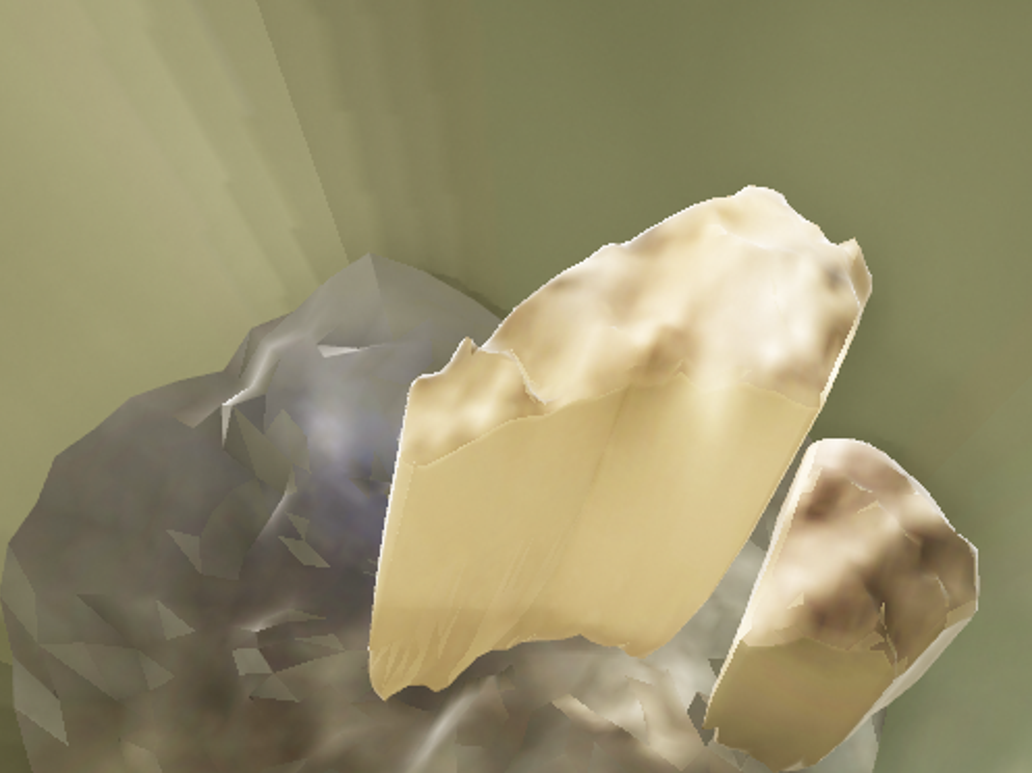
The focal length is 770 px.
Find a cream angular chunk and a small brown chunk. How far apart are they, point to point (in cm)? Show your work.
Cream angular chunk: at (686, 364), depth ~ 13.2 cm
Small brown chunk: at (893, 607), depth ~ 12.9 cm
Offset across the image ~ 5.4 cm
Depth offset = 13.2 - 12.9 = 0.3 cm
Straight-line distance = sqrt(offset across the image**2 + depth offset**2) = sqrt(5.4**2 + 0.3**2) = 5.4 cm
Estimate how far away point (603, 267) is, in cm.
14.3
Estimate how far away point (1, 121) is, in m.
0.171
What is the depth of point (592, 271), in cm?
14.4
